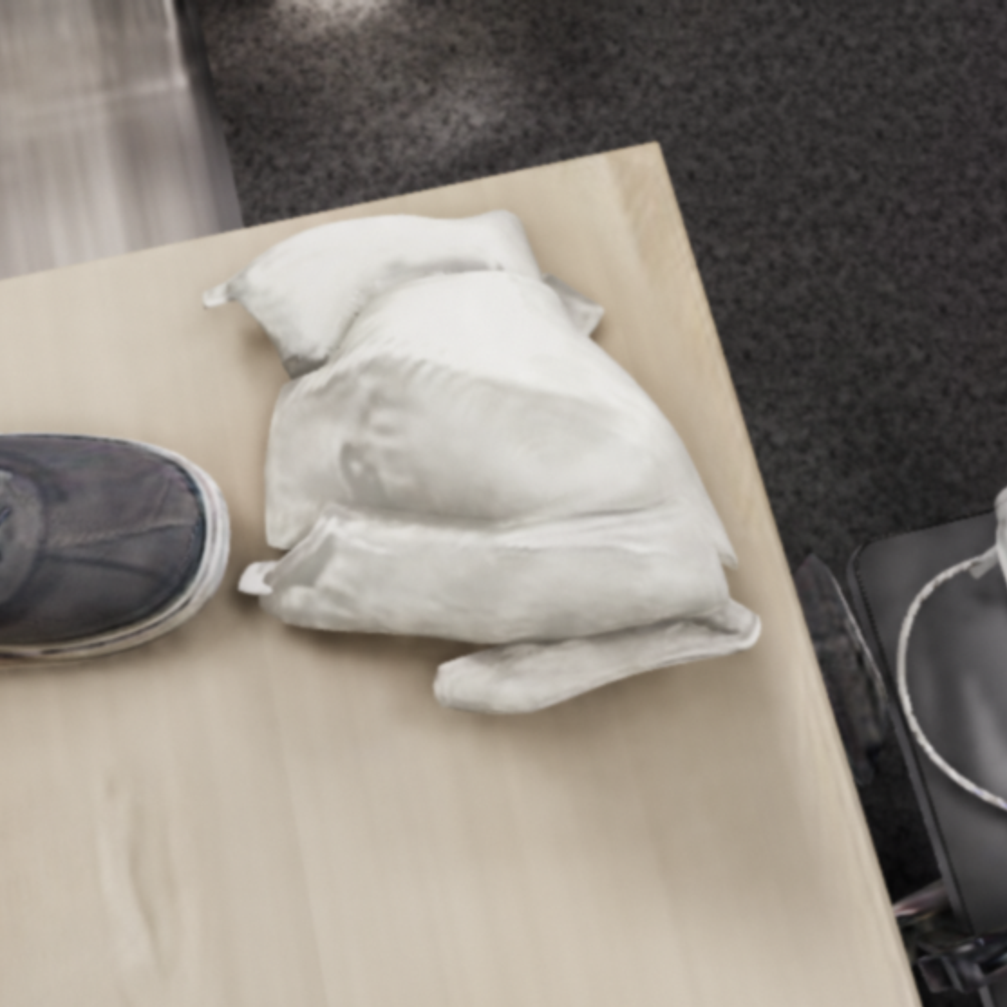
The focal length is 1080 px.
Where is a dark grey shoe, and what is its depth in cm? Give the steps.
Position in the image: (35, 537)
Edges: (71, 434), (71, 663)
Size in pixels = 663 − 434 = 229 px
Real size ≈ 8.6 cm
Depth = focal length × real size ÷ size in pixels = 1080 × 8.6 ÷ 229 = 40.6 cm
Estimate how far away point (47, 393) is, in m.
0.442
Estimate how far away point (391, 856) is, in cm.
39.9
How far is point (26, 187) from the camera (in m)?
1.418
